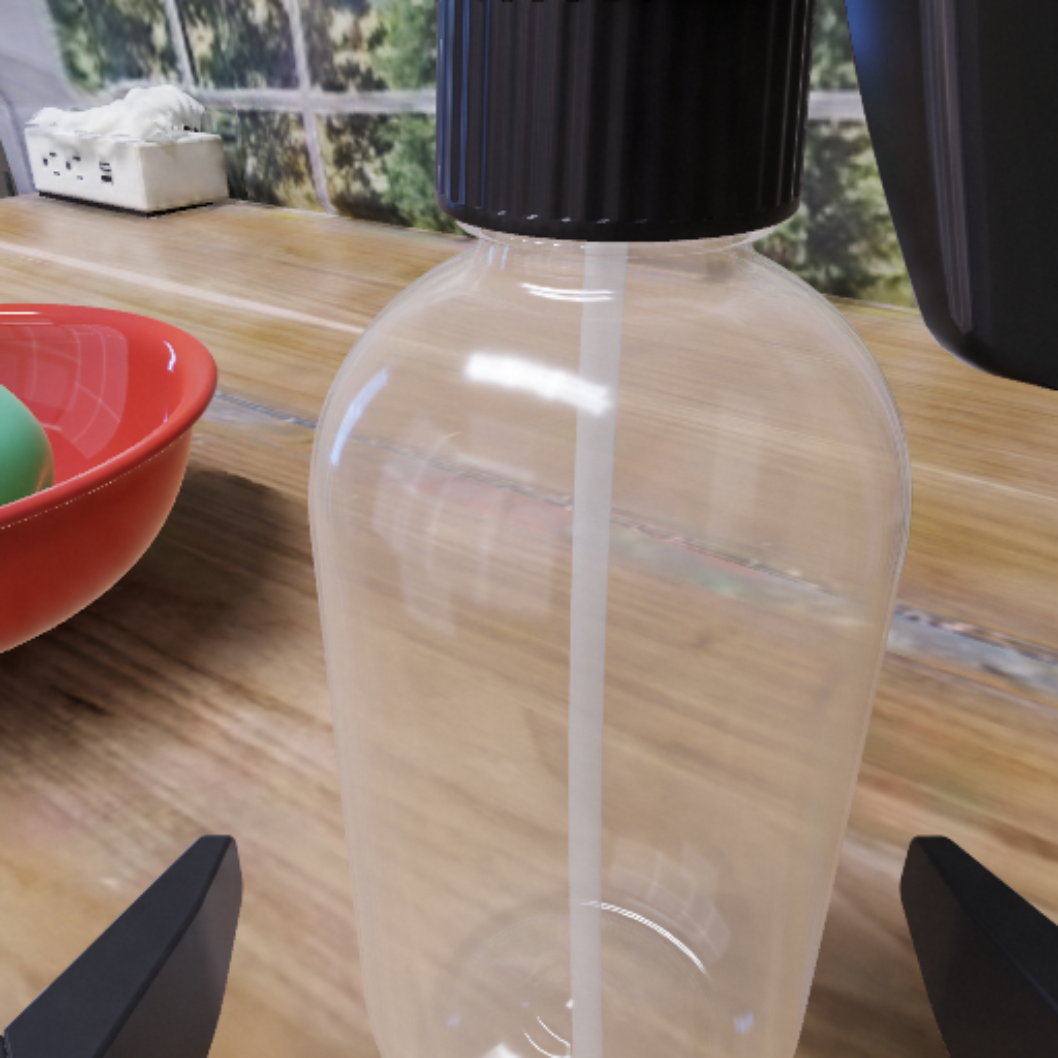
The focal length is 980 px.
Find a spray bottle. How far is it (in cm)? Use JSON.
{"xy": [558, 441], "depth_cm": 7.5}
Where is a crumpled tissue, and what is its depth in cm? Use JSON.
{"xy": [122, 116], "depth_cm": 66.8}
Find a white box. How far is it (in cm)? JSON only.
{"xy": [174, 168], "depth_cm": 66.8}
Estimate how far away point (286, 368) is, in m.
0.41
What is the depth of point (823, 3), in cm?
43.9
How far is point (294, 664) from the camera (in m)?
0.23
